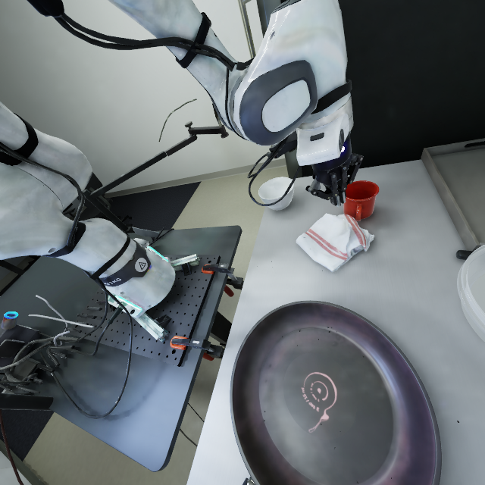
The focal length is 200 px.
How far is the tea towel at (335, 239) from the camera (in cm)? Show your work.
Actual size ~ 16.0 cm
Opposite edges: (315, 260), (355, 220)
Size in pixels = sqrt((355 - 315)**2 + (260 - 220)**2) = 57 px
Distance from the camera = focal length * actual size / size in pixels = 200 * 16.0 / 57 = 56.1 cm
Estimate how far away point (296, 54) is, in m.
0.241
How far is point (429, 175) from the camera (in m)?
0.613
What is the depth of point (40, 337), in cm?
67.7
